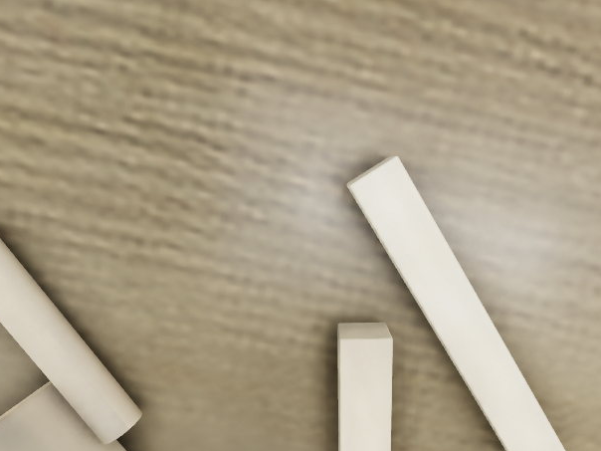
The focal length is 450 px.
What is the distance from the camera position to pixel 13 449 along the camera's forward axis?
7.4 cm

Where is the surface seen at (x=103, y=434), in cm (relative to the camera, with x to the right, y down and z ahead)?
(-3.8, 4.2, 8.7)

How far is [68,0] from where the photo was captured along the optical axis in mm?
88

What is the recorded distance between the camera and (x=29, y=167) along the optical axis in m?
0.091

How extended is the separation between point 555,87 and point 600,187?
21 millimetres

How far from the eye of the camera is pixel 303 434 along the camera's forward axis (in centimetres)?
9.4

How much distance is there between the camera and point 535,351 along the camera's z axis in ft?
0.297

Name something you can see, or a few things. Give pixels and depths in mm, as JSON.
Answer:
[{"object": "small wooden rod", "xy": [31, 321], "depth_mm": 86}]

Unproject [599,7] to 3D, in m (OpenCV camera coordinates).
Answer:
(0.055, -0.039, 0.084)

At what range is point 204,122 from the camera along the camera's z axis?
8.9 cm

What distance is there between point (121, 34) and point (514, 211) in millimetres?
81

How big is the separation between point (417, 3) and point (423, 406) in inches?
3.13

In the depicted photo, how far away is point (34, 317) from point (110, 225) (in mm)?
22

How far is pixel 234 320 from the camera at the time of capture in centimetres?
9.2

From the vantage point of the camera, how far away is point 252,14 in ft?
0.284
